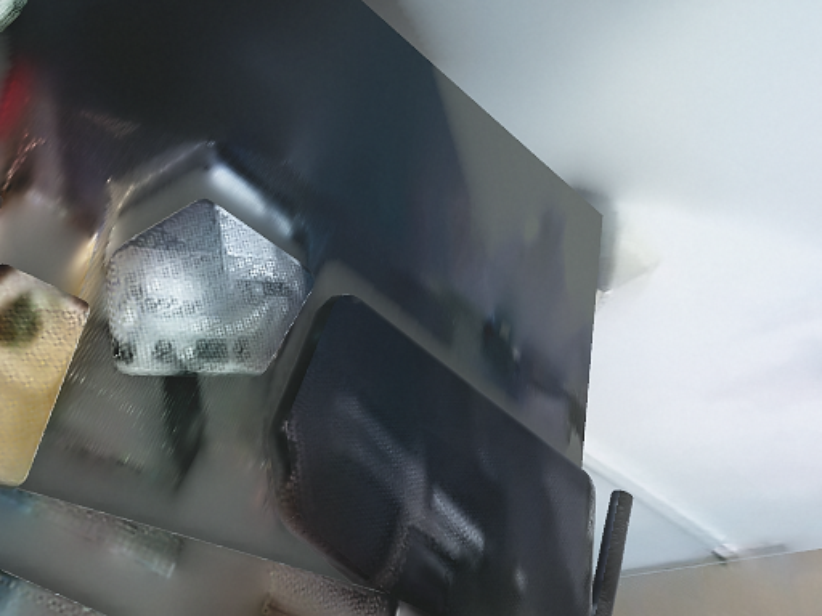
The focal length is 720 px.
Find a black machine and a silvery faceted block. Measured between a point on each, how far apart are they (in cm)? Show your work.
Black machine: at (472, 539), depth ~ 29.1 cm
Silvery faceted block: at (204, 276), depth ~ 26.6 cm
Difference in the image plane ~ 14.7 cm
Depth difference = 29.1 - 26.6 = 2.5 cm
Total distance = sqrt(difference in the image plane**2 + depth difference**2) = sqrt(14.7**2 + 2.5**2) = 14.9 cm
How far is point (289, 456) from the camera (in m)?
0.26
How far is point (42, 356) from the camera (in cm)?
20.6
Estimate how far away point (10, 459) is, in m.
0.19
